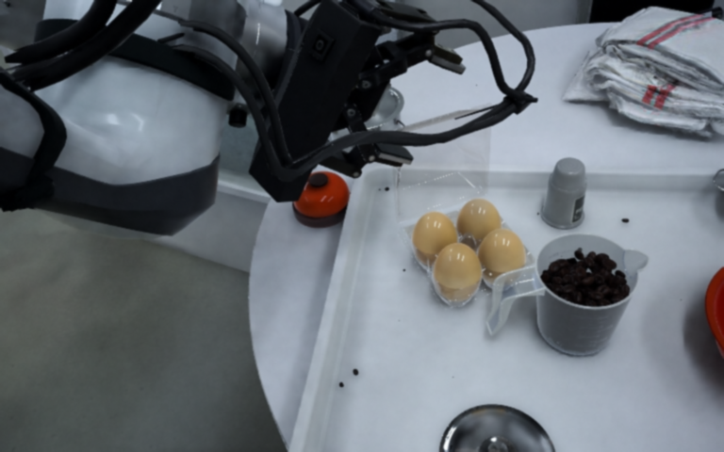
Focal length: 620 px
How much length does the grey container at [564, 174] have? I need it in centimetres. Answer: 7.9
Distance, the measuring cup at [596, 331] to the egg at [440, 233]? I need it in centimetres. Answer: 16.4
